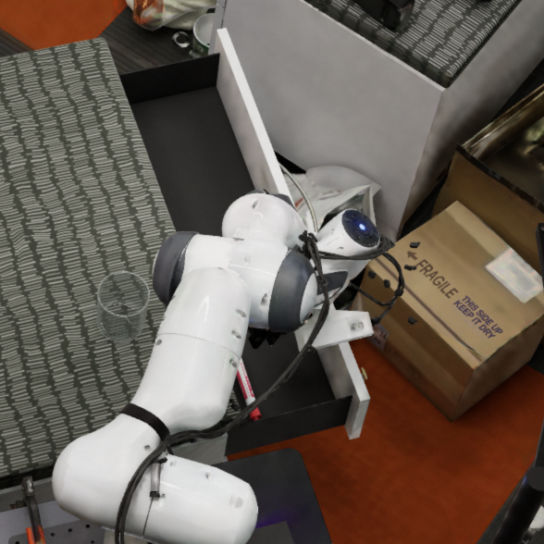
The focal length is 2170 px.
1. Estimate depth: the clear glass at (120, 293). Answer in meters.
3.41 m.
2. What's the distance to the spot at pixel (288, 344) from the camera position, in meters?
3.64 m.
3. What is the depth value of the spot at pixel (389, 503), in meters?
3.96 m.
